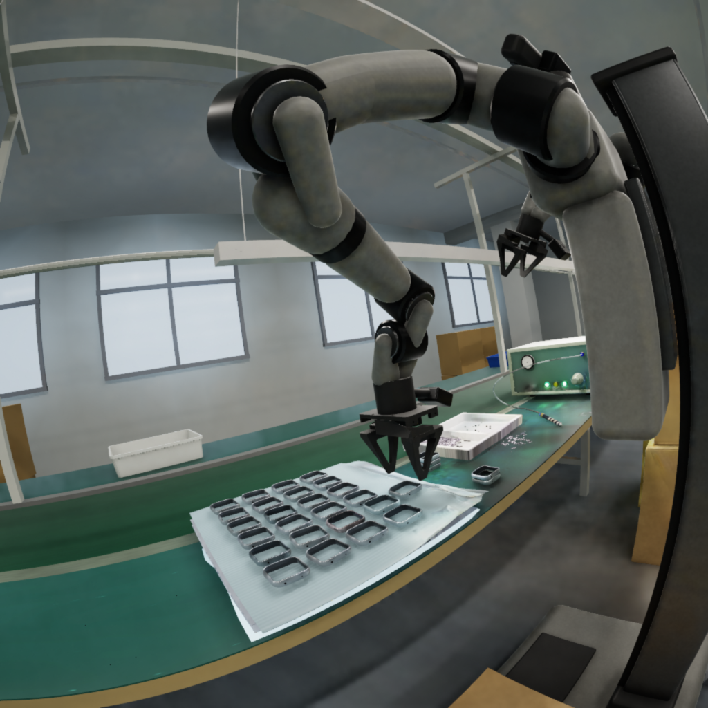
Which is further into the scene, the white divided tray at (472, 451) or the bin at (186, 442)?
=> The bin.
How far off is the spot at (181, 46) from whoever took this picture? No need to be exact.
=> Roughly 0.66 metres.
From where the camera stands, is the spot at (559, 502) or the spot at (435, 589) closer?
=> The spot at (435, 589).
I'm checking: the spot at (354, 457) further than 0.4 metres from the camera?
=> Yep.
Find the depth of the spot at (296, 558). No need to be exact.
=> Roughly 0.34 metres.
